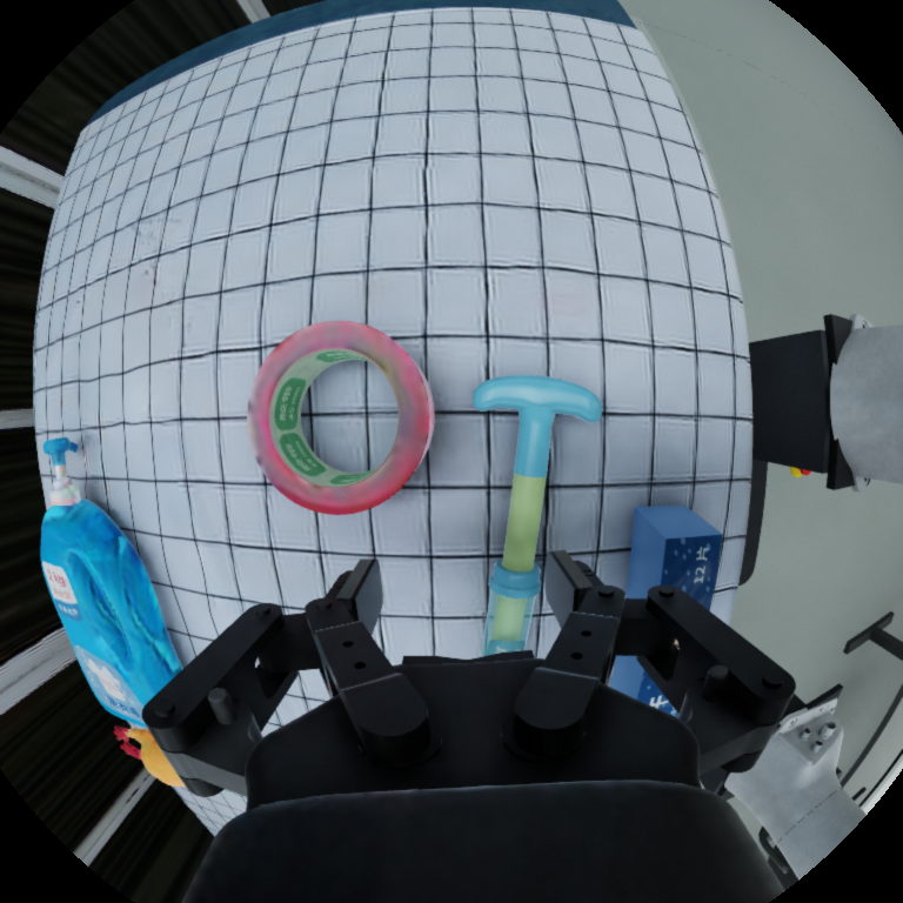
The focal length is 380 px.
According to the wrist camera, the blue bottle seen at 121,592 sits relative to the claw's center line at 7.0cm down.
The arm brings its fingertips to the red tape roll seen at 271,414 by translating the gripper 10.8cm to the left, 6.6cm up and 5.8cm forward.
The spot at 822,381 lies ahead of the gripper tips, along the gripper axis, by 10.5cm.
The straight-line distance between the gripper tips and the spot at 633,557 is 16.2cm.
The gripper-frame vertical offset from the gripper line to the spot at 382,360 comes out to 9.3cm up.
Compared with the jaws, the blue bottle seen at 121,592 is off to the left.
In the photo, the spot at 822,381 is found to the right of the gripper.
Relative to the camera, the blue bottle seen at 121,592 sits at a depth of 21.2cm.
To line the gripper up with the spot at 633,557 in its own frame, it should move 12.6cm to the right and 3.7cm down.
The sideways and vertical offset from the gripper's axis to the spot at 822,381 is 35.2cm to the right and 10.8cm up.
